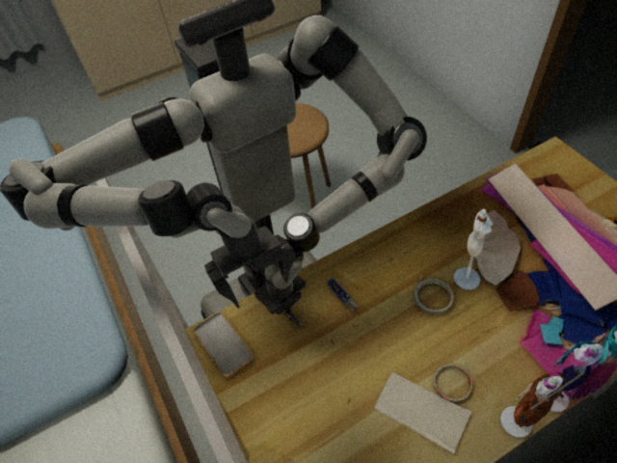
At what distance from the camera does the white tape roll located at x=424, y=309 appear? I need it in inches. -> 47.2 inches
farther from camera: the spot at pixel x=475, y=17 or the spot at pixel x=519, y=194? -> the spot at pixel x=475, y=17
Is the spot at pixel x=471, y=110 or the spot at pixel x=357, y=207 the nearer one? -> the spot at pixel x=357, y=207
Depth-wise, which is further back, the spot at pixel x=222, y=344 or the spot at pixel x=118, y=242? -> the spot at pixel x=118, y=242
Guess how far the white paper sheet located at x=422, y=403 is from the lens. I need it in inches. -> 42.4 inches
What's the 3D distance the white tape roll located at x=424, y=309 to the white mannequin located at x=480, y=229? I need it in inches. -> 10.0 inches
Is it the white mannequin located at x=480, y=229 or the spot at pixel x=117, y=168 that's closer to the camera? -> the spot at pixel x=117, y=168
